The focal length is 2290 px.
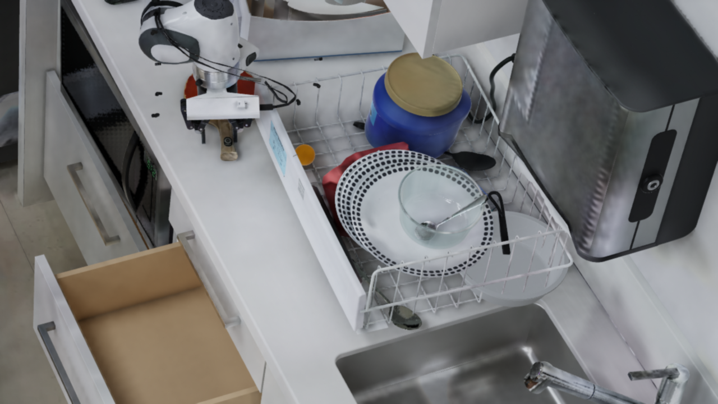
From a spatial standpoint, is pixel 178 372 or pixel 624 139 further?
pixel 178 372

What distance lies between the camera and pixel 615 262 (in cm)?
410.9

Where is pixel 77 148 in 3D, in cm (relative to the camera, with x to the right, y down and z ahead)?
(-61.1, -11.5, 497.0)

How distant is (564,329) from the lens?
415.0 cm

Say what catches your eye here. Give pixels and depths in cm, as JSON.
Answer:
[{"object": "long white panel", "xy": [317, 233], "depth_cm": 411.8}]

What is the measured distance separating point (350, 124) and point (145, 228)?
20.46 inches

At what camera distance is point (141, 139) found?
14.842 feet

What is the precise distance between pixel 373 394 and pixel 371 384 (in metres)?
0.02

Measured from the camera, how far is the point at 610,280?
13.604 feet

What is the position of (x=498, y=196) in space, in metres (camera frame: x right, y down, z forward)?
(0.260, -0.010, 4.255)

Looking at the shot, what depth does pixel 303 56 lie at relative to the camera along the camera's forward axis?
14.912 ft

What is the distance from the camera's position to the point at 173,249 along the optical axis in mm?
4490

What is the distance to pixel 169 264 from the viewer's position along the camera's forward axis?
177.85 inches

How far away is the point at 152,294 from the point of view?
4567 millimetres

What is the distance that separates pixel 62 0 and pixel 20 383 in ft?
2.83

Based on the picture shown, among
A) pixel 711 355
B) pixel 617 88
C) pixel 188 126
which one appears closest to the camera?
pixel 617 88

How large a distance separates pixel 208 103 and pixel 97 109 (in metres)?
0.65

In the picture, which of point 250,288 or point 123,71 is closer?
point 250,288
